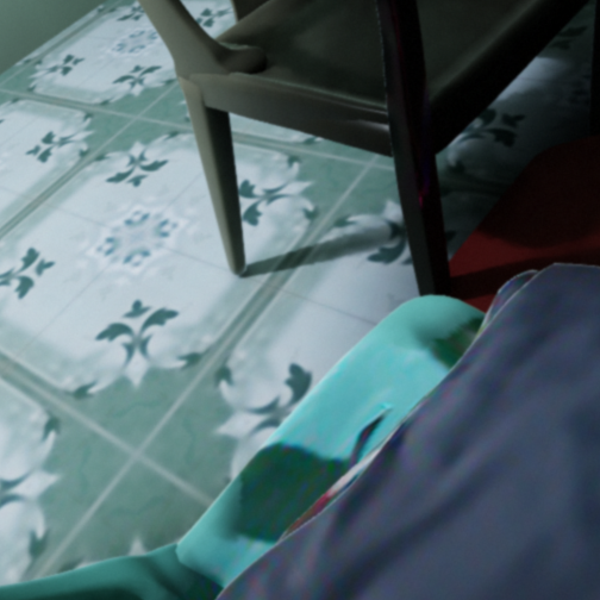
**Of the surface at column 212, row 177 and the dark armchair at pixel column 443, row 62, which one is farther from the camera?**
The surface at column 212, row 177.

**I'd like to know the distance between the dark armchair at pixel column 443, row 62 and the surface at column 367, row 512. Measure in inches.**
21.9 inches.

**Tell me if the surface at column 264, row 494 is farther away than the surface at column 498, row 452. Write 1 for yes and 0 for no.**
1

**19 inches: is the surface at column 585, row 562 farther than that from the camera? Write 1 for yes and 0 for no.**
0

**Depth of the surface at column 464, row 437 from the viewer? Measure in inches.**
10.6 inches.

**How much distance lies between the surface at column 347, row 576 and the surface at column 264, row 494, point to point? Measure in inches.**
5.3 inches.

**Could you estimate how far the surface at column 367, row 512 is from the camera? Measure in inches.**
10.4 inches.

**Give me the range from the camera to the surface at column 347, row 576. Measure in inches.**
9.7 inches.

